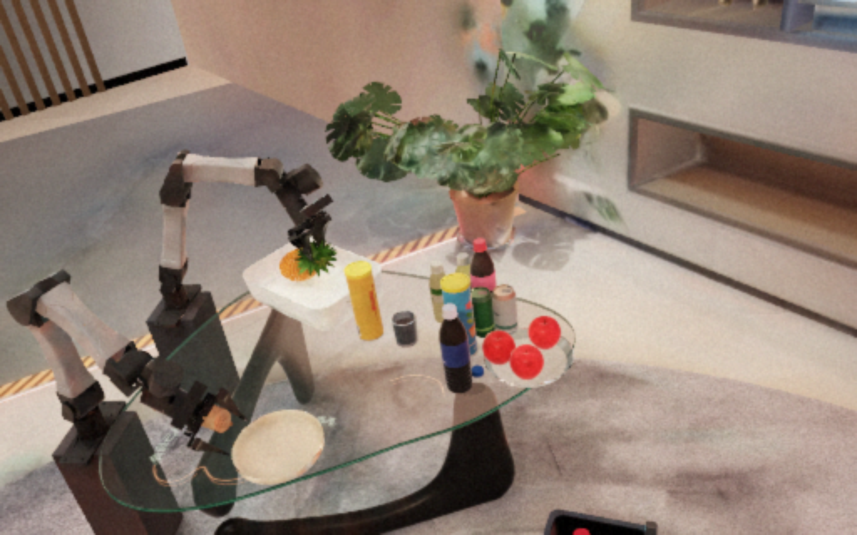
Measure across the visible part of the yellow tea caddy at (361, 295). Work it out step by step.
Actual size ≈ 20.9 cm
Opposite edges: (355, 261), (371, 340)
Size in pixels = √((371 − 355)² + (340 − 261)²) = 81 px
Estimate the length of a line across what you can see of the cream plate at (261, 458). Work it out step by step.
Actual size ≈ 19.5 cm
Opposite edges: (236, 468), (321, 426)
Size in pixels = √((321 − 236)² + (468 − 426)²) = 95 px
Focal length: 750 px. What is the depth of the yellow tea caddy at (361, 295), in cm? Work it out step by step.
Distance = focal length × actual size ÷ size in pixels = 750 × 20.9 ÷ 81 = 193.5 cm
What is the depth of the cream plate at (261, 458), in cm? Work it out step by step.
Distance = focal length × actual size ÷ size in pixels = 750 × 19.5 ÷ 95 = 153.9 cm
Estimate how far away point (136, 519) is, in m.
1.78
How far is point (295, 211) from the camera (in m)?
1.95
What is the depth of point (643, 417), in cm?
208.0
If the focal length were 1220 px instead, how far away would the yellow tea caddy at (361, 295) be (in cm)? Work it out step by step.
Distance = focal length × actual size ÷ size in pixels = 1220 × 20.9 ÷ 81 = 314.8 cm
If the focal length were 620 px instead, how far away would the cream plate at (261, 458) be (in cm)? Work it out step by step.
Distance = focal length × actual size ÷ size in pixels = 620 × 19.5 ÷ 95 = 127.3 cm
